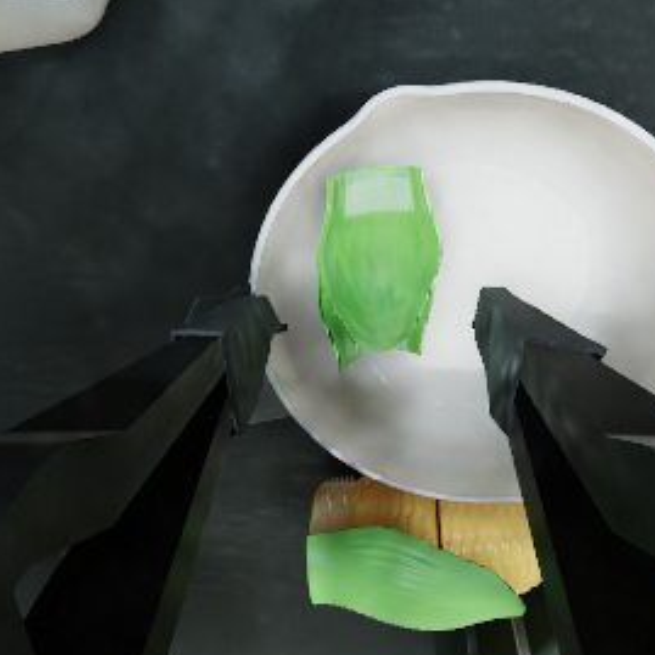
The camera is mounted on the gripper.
Work out how far the green toy located at <373, 286> is from the camera's viewpoint.
A) 29.6 cm
B) 6.7 cm
C) 14.1 cm
-> C
closer to camera: the surface at <269, 573> or the surface at <381, 86>?
A) the surface at <269, 573>
B) the surface at <381, 86>
-> B
Given the surface at <247, 62> and the surface at <225, 222>, return the one closer to the camera.
A) the surface at <247, 62>
B) the surface at <225, 222>
-> A
Using depth, how far is the green toy located at <373, 286> from the surface at <247, 62>?
A) 3.6 cm
B) 7.5 cm
-> B
Camera-to-surface at <590, 86> range?
A) 10.5 cm
B) 6.9 cm
-> A
What distance is the surface at <556, 217> from the camera at?
A) 5.9 cm
B) 25.7 cm
C) 12.3 cm
D) 2.8 cm
-> C
